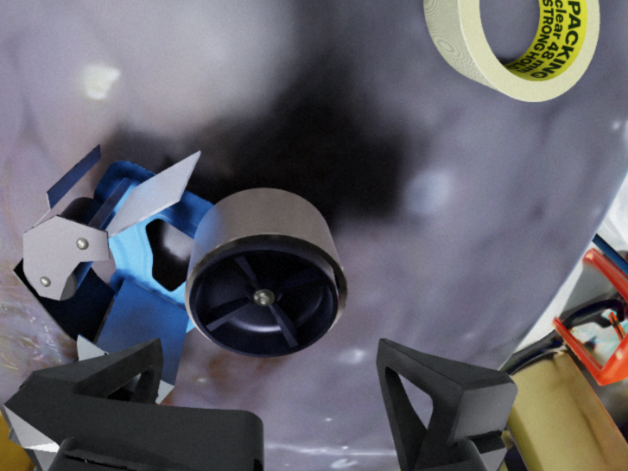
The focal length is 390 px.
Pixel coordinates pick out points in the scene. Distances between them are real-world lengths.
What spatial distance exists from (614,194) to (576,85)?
0.406 ft

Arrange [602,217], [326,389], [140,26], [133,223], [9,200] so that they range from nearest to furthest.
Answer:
[133,223] → [140,26] → [9,200] → [602,217] → [326,389]

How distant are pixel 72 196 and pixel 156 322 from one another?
0.110 m

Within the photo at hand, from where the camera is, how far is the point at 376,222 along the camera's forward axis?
0.276m

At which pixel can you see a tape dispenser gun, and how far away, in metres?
(126, 216), 0.162 metres

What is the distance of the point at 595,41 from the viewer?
0.168m

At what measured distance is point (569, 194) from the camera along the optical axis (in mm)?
282

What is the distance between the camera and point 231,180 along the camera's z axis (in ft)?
0.812

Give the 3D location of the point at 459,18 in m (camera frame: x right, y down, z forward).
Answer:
(0.073, -0.103, 0.161)

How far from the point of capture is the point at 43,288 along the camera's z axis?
0.160m

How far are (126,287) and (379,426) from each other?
1.147 ft

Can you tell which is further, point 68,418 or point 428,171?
point 428,171

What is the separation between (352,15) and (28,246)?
21.1 cm

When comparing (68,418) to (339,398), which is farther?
(339,398)

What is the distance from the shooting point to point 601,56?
0.220m

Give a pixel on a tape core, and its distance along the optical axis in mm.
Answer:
[244,226], 181 mm

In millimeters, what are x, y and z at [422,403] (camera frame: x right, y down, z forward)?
(129, 194, 417)

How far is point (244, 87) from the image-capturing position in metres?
0.216

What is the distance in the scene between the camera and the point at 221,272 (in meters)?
0.197
